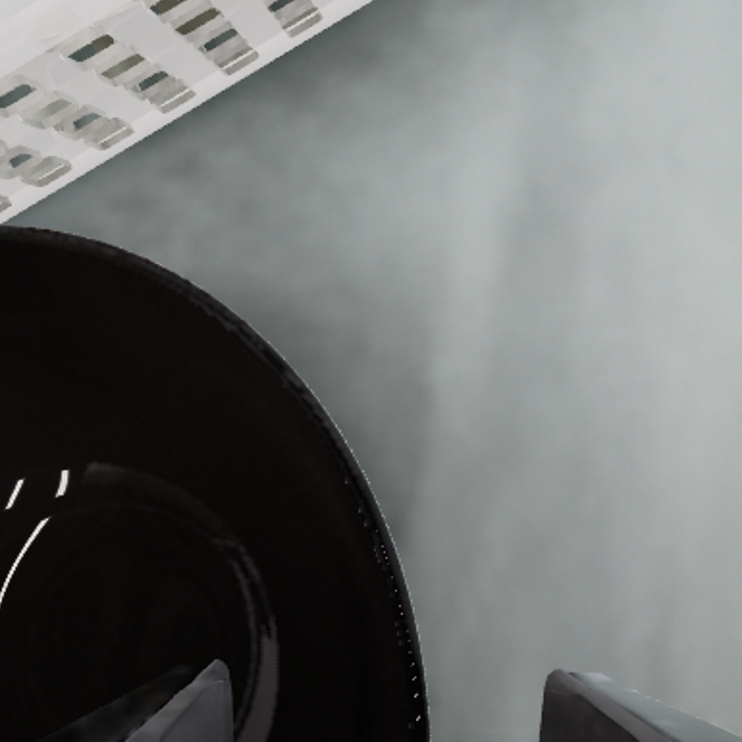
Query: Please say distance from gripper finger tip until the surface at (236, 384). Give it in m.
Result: 0.047 m
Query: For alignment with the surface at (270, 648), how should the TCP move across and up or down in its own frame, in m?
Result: left: 0.016 m; down: 0.047 m
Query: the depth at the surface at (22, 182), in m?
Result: 0.157 m
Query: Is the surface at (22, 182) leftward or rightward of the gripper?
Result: left
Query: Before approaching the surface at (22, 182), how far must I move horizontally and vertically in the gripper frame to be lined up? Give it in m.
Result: left: 0.057 m; up: 0.014 m
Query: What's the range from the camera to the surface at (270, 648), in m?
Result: 0.151 m
